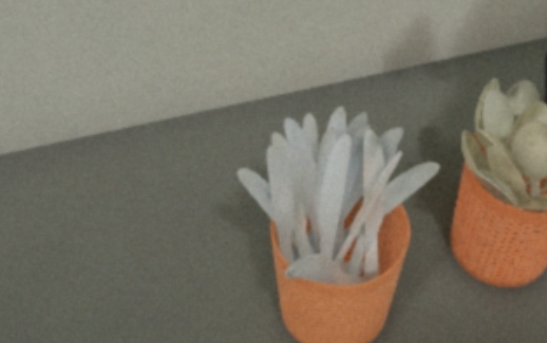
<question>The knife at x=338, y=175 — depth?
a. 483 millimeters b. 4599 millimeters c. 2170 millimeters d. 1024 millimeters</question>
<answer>a. 483 millimeters</answer>
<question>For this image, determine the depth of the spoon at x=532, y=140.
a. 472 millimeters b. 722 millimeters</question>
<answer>a. 472 millimeters</answer>
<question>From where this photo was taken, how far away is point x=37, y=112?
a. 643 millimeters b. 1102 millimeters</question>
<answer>a. 643 millimeters</answer>
